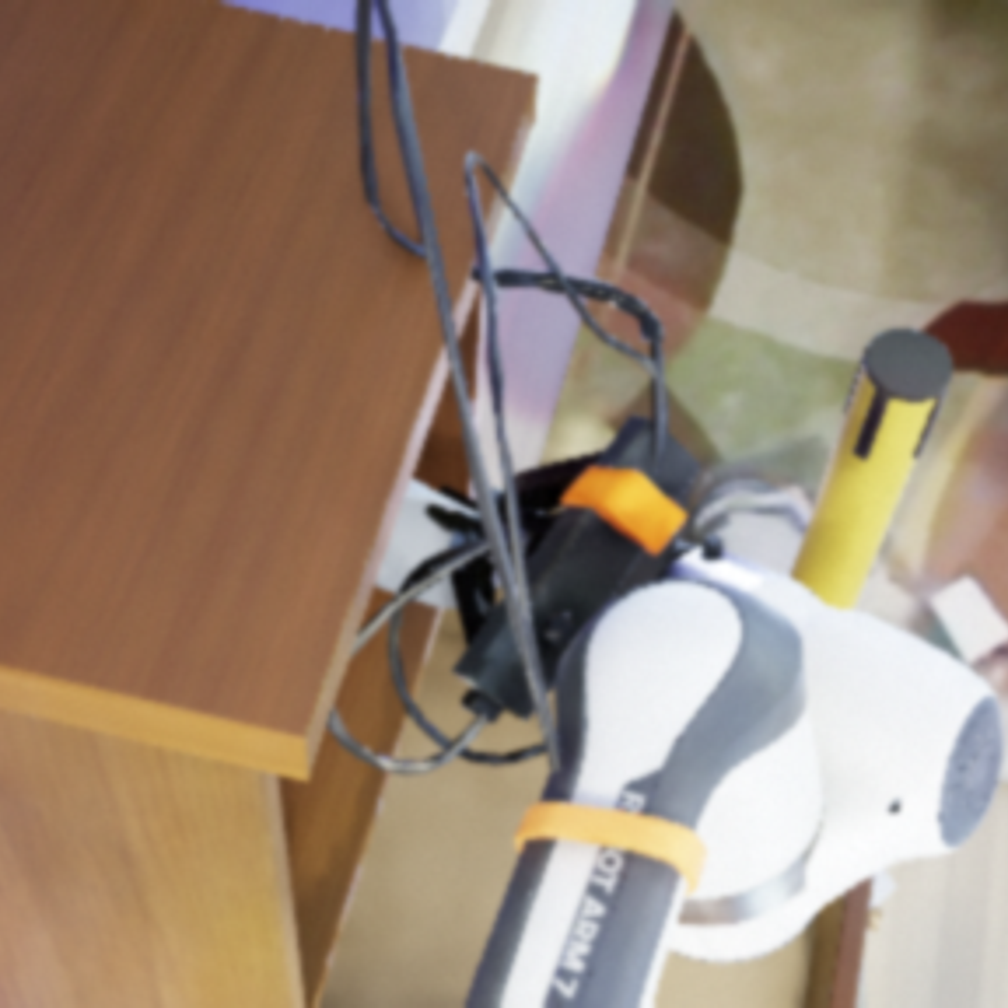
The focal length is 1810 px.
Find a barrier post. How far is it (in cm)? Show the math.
Location: (834, 547)
Edge pixels: (833, 452), (906, 480)
Span in the image = √((906 - 833)² + (480 - 452)²) = 78 px
Actual span ≈ 6.5 cm
Distance from the camera = focal length × actual span / span in the image = 1810 × 6.5 / 78 = 150.8 cm
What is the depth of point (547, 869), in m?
0.66
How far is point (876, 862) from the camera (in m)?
0.78
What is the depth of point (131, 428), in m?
0.74
